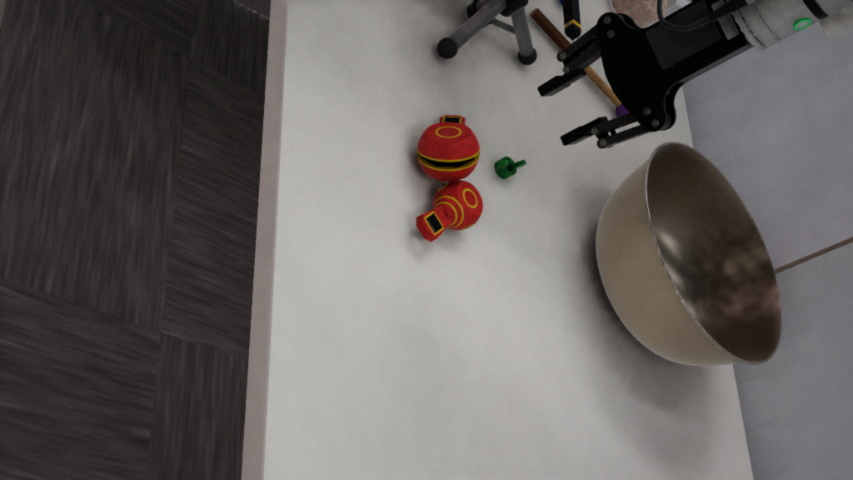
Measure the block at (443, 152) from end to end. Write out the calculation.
Real span: about 5.0 cm
Edge pixels: (421, 166), (474, 134)
Span in pixels = sqrt((474 - 421)^2 + (166 - 134)^2) = 62 px
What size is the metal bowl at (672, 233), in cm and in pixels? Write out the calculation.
Real span: about 19.2 cm
Edge pixels: (636, 169), (733, 364)
Span in pixels = sqrt((733 - 636)^2 + (364 - 169)^2) = 218 px
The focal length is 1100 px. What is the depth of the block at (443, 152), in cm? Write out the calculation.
Distance = focal length * real span / span in pixels = 1100 * 5.0 / 62 = 88.7 cm
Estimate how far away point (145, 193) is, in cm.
165.0
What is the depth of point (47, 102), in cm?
158.5
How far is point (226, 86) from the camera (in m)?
1.87
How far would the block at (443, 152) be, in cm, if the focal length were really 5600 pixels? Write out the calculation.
Distance = focal length * real span / span in pixels = 5600 * 5.0 / 62 = 451.6 cm
